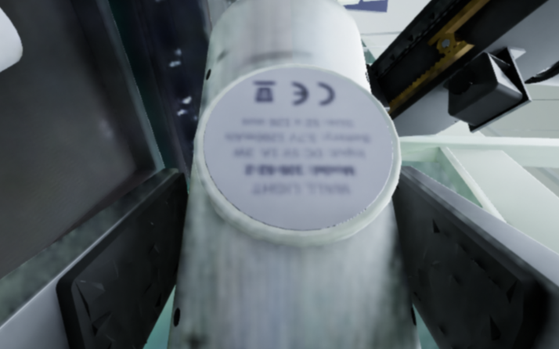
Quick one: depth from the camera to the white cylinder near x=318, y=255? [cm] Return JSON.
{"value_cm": 4.7}
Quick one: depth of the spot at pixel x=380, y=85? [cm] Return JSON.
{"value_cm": 19.2}
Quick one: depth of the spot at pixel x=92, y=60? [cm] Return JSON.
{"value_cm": 27.2}
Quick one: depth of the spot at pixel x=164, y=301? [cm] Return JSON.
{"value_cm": 6.2}
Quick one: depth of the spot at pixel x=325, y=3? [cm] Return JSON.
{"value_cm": 7.7}
